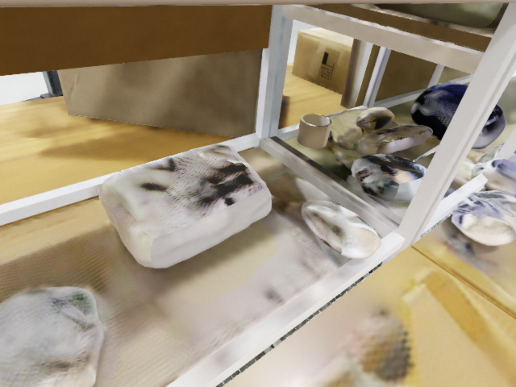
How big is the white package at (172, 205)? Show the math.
True size ≈ 25.9 cm
Edge pixels: (118, 232), (252, 168)
Size in pixels = √((252 - 118)² + (232 - 168)²) = 148 px
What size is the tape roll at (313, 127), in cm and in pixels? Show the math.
True size ≈ 8.0 cm
Edge pixels: (299, 127), (328, 134)
Size in pixels = √((328 - 299)² + (134 - 127)²) = 30 px
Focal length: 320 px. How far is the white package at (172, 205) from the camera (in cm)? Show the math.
Depth = focal length × true size / size in pixels = 320 × 25.9 / 148 = 56.0 cm
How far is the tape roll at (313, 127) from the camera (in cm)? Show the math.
Depth = focal length × true size / size in pixels = 320 × 8.0 / 30 = 85.3 cm
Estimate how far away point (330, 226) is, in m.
0.547
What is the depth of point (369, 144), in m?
0.849
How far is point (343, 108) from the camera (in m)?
1.114
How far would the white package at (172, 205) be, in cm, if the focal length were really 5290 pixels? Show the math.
Depth = focal length × true size / size in pixels = 5290 × 25.9 / 148 = 925.8 cm
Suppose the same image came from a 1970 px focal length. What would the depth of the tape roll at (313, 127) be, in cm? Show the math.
Depth = focal length × true size / size in pixels = 1970 × 8.0 / 30 = 525.3 cm
